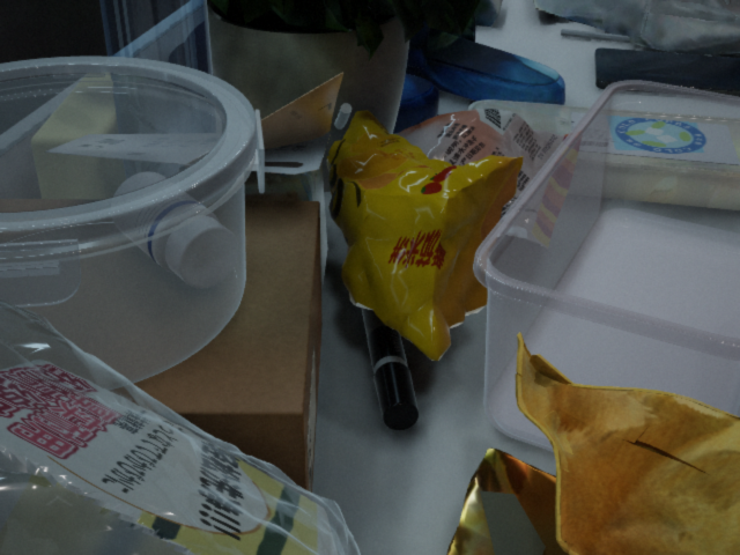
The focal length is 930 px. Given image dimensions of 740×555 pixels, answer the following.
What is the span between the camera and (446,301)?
470 mm

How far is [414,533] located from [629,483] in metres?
0.116

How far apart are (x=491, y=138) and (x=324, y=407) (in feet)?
0.712

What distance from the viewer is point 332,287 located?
1.895ft

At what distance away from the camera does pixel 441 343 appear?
45.5 centimetres

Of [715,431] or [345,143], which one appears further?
[345,143]

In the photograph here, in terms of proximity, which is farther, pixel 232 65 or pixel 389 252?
pixel 232 65

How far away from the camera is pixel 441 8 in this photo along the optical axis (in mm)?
602

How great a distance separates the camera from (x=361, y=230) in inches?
19.01

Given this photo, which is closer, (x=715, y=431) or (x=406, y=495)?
(x=715, y=431)

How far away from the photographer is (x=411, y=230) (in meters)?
0.468

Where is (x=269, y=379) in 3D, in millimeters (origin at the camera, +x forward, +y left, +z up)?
(369, 40, -41)

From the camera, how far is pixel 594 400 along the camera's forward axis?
358 mm

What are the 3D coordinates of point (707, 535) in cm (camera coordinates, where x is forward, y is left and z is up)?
(31.4, -11.4, -8.7)

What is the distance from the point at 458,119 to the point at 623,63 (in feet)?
1.223

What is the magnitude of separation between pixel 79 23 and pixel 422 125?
0.363m

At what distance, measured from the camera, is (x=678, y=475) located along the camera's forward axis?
1.057ft

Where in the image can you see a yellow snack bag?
(400, 263)
